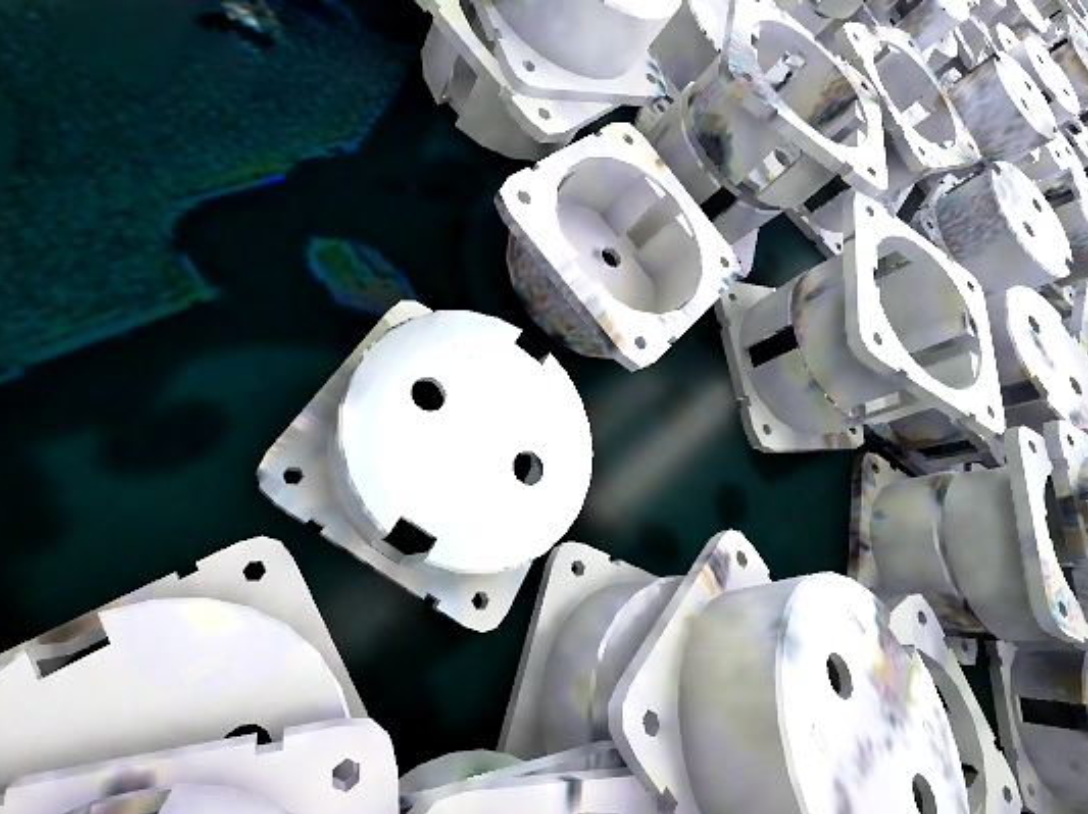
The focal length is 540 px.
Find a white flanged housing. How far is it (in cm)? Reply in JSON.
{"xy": [911, 307], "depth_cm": 13.8}
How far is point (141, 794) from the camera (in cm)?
4.9
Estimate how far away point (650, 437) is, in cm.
12.3
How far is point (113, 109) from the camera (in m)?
0.092
